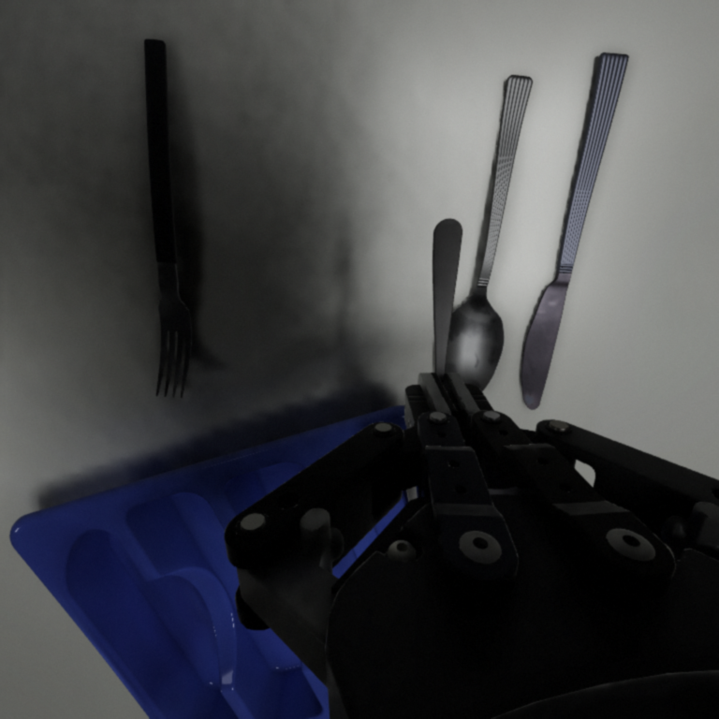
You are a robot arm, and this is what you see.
- From the fingertips, how would one move along the gripper's axes to arrive at the cutlery at [608, 63]?
A) right: 0.10 meters, down: 0.15 meters, forward: 0.09 meters
B) right: 0.10 meters, up: 0.15 meters, forward: 0.09 meters
C) left: 0.10 meters, up: 0.15 meters, forward: 0.09 meters
D) left: 0.10 meters, down: 0.15 meters, forward: 0.09 meters
- B
- The spoon at [479, 319] left of the gripper?
A) Yes
B) No
- B
- How far are you from the fork at [156, 80]? Measure from the fingertips.
A) 0.21 meters
B) 0.10 meters
- A
- Along the tool's pointing axis, how far past the tip is the spoon at [479, 319]?
A) 0.09 meters
B) 0.05 meters
C) 0.16 meters
- A
